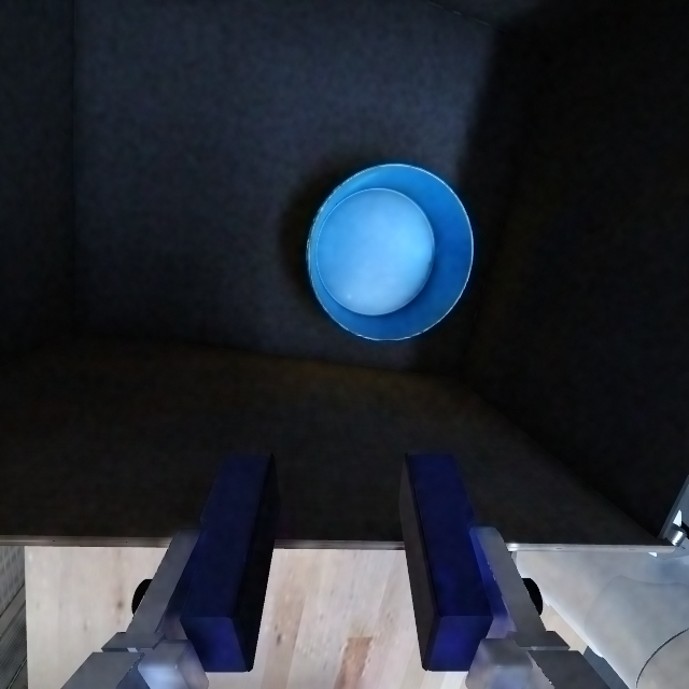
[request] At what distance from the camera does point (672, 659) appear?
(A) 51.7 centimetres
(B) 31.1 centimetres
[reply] B
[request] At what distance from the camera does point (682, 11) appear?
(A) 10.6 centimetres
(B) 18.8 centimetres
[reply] B
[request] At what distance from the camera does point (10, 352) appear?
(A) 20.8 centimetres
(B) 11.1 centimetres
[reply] A
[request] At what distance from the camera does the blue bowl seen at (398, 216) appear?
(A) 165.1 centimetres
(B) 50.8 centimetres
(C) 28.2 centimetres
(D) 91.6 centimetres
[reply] C
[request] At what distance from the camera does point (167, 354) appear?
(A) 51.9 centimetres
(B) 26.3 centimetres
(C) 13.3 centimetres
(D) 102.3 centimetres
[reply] B
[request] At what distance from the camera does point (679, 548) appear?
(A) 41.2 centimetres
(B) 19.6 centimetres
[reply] A
